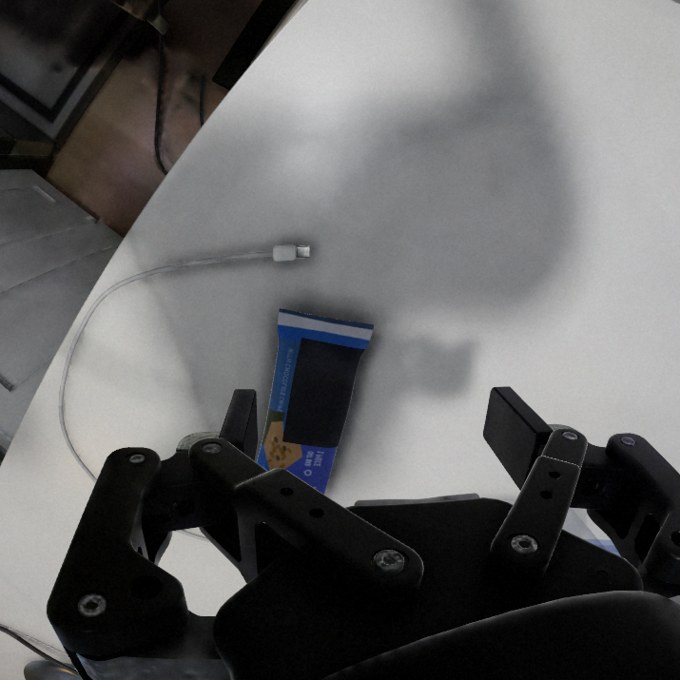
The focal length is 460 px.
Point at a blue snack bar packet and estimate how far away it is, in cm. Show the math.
Pixel: (322, 343)
Endpoints: (270, 395), (348, 409)
Size in pixels = √((348 − 270)² + (409 − 395)²) = 79 px
Physical size ≈ 4.4 cm
Distance from the camera = focal length × physical size ÷ size in pixels = 460 × 4.4 ÷ 79 = 25.6 cm
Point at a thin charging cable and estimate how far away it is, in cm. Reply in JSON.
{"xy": [297, 251], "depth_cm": 23.2}
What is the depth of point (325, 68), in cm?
20.7
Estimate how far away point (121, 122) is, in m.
1.05
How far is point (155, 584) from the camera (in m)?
0.07
